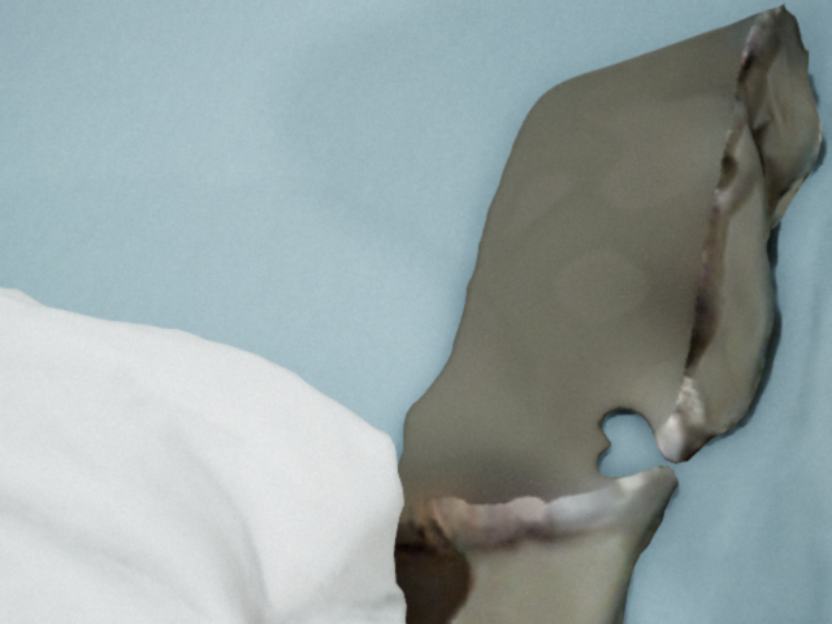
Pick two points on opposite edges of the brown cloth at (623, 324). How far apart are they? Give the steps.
True size ≈ 11.6 cm
Edge pixels: (474, 265), (760, 378)
Size in pixels = sqrt((760 - 474)^2 + (378 - 265)^2) = 308 px
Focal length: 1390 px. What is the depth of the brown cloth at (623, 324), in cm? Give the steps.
Distance from the camera = focal length * true size / size in pixels = 1390 * 11.6 / 308 = 52.4 cm
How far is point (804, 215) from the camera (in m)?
0.54
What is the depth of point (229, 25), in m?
0.65
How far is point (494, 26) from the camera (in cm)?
62.7
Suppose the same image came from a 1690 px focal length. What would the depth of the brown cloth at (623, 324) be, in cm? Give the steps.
Distance from the camera = focal length * true size / size in pixels = 1690 * 11.6 / 308 = 63.6 cm
